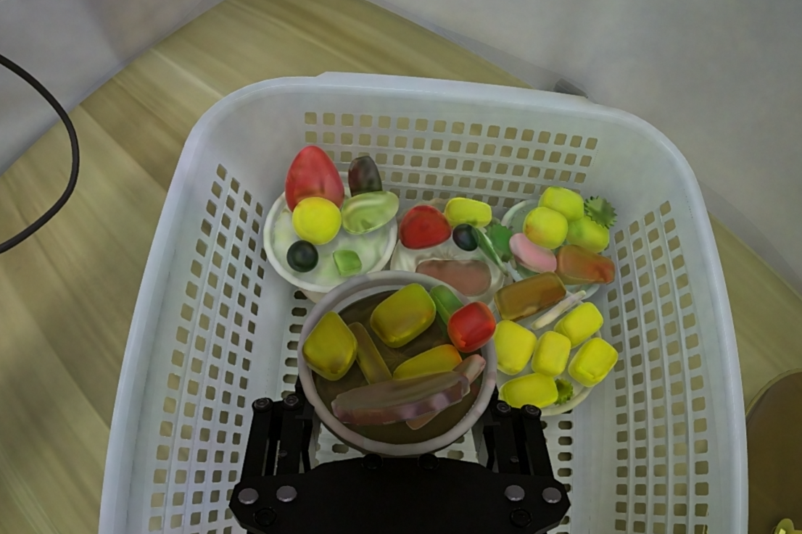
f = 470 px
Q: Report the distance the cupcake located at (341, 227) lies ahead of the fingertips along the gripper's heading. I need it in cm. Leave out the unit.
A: 7.6
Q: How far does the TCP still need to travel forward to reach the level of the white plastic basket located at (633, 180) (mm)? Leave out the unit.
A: 93
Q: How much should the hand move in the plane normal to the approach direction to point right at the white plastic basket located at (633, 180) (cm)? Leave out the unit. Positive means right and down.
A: [13.7, -5.9]
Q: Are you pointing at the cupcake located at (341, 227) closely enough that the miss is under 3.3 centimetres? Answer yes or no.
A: no
